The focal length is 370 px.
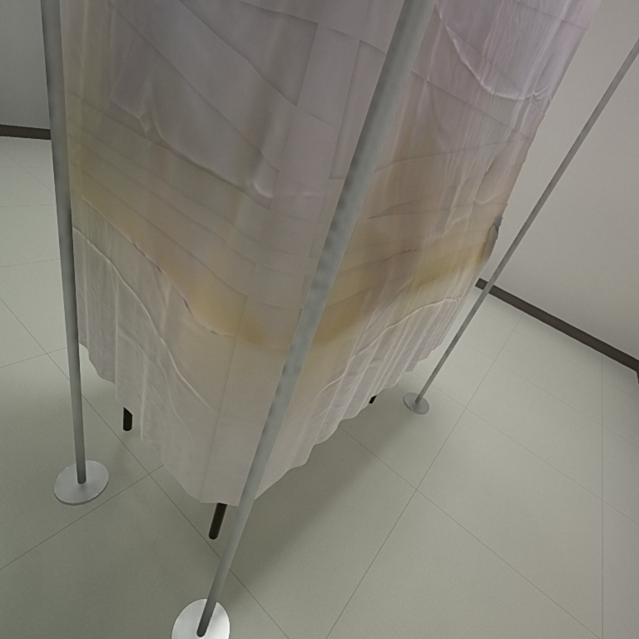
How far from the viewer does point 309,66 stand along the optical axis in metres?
0.349

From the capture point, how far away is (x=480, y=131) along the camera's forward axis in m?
0.692

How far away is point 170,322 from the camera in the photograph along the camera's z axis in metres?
0.532

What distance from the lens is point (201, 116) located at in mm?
429

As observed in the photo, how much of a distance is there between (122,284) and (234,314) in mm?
276

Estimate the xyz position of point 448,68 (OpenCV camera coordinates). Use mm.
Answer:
(179, -347, 511)

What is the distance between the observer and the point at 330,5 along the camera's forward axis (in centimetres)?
32.8

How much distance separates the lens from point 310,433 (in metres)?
0.693

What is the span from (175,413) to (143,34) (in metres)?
0.507

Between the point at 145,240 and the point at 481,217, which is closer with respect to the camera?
the point at 145,240

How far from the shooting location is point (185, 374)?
52.6 cm

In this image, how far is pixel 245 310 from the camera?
441mm

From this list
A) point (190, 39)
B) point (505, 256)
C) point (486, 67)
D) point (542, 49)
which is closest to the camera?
point (190, 39)

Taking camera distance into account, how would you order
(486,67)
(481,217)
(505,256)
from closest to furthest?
(486,67) → (481,217) → (505,256)

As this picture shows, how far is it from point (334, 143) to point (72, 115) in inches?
19.18

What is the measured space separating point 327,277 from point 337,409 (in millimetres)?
493

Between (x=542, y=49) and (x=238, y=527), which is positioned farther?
(x=542, y=49)

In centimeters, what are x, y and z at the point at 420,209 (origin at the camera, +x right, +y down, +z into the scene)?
(16.9, -18.4, 61.9)

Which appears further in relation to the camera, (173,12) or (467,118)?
(467,118)

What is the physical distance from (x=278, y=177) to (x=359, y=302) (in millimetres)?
233

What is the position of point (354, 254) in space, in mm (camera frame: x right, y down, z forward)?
(46, -87, 490)

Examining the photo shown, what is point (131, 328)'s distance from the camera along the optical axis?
2.062 feet

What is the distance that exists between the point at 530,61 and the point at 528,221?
1.823 ft
